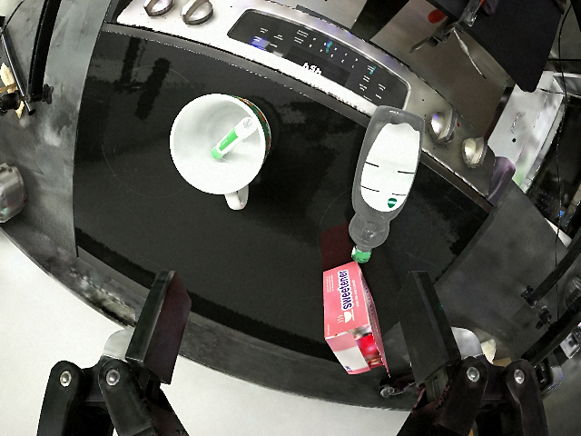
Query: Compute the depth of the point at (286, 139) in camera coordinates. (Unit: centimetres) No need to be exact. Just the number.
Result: 36
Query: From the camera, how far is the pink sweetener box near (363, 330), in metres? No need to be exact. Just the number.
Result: 0.31
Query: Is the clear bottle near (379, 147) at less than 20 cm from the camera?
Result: No
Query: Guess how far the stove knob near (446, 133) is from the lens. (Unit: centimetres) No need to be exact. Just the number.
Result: 31
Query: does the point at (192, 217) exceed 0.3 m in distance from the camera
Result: Yes
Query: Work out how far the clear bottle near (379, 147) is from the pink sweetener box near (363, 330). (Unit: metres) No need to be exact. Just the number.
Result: 0.24
